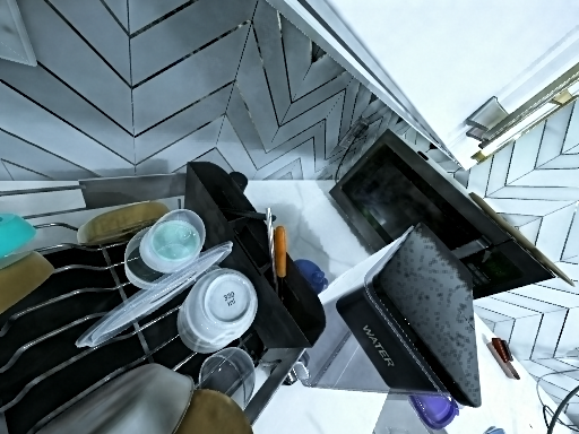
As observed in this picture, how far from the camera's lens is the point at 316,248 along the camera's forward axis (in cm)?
55.5

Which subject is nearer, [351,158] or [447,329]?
[447,329]

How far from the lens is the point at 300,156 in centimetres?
63.0

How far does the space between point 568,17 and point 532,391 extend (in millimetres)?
1220

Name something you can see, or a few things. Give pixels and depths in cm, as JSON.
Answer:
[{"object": "water dispenser", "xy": [442, 320], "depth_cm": 19.4}, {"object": "clear lid", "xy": [97, 332], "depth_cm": 13.5}]

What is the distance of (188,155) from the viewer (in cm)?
40.9

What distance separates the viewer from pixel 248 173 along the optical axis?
0.562m

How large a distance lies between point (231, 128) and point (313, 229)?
377 mm

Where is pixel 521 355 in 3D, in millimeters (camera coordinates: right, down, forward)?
(967, 576, 755)

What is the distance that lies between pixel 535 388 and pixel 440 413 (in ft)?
2.306

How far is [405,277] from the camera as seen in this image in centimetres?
20.6

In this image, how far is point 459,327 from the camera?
0.670 feet

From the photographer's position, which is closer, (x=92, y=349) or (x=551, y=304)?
(x=92, y=349)

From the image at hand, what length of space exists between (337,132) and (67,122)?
633mm

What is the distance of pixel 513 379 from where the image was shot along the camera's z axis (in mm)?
641

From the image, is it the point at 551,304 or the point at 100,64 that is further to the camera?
the point at 551,304

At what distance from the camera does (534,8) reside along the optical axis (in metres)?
0.074

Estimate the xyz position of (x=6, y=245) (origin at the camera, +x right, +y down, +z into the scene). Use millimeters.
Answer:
(-217, 22, 139)
